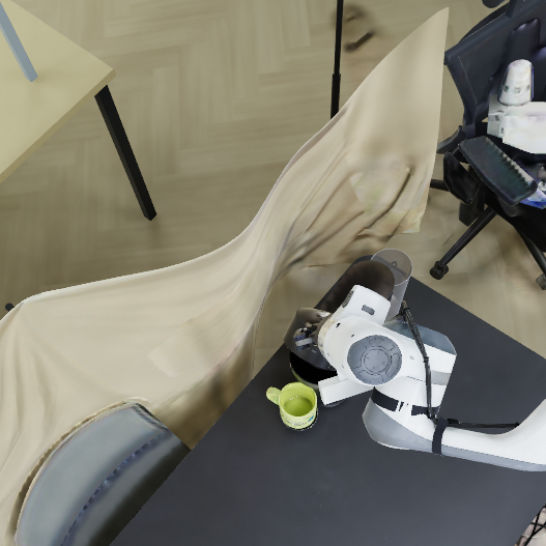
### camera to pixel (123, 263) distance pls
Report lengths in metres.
2.67 m

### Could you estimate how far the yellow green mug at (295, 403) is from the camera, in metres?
1.55 m

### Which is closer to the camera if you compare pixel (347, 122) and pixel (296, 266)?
pixel (347, 122)

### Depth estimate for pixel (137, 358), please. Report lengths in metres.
1.44 m

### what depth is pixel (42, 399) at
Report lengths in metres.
1.33 m

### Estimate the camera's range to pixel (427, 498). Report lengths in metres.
1.47 m

